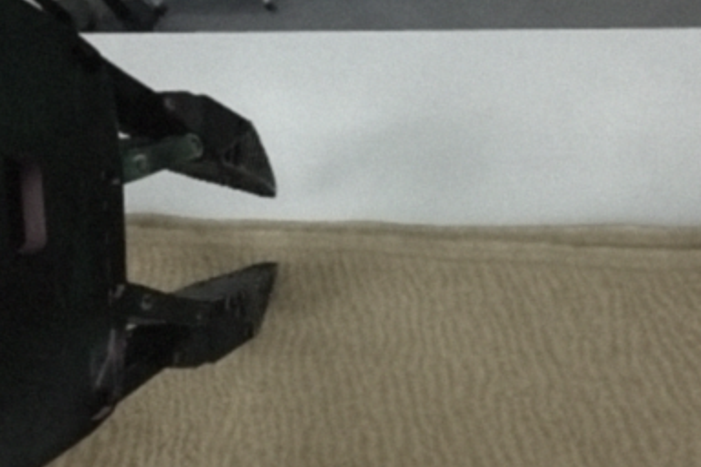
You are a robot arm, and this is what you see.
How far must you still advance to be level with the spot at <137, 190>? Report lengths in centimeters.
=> Measured along the approach axis, the fingertips are short of the spot at <137, 190> by 2.2 centimeters.
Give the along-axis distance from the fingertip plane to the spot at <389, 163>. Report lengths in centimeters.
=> To be level with the spot at <389, 163>, the gripper must still advance 2.6 centimeters.
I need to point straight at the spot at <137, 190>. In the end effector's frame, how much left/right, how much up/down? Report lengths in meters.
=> To center the spot at <137, 190> on the tool axis, the gripper moves 0.109 meters to the left and 0.028 meters up.
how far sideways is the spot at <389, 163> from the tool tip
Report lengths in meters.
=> To be in line with the spot at <389, 163>, the fingertips should slide 0.073 meters to the right.
